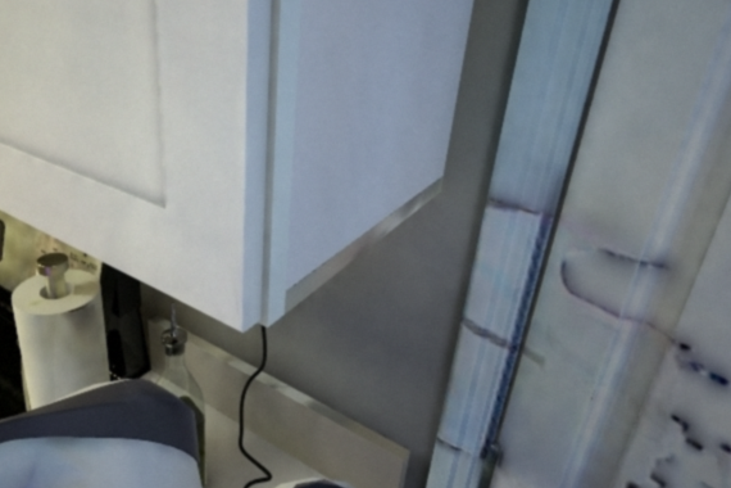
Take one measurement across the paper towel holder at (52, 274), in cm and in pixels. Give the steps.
Actual span: about 5.7 cm
Endpoints: (52, 253), (52, 299)
Span in pixels = 299 - 253 = 46 px
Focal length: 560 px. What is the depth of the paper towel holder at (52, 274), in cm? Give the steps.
Distance = focal length * actual span / span in pixels = 560 * 5.7 / 46 = 69.4 cm
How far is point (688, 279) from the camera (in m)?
0.466
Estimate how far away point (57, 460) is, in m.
0.270
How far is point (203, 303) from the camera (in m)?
0.368
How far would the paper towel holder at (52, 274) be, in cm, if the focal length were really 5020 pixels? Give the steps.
Distance = focal length * actual span / span in pixels = 5020 * 5.7 / 46 = 622.0 cm
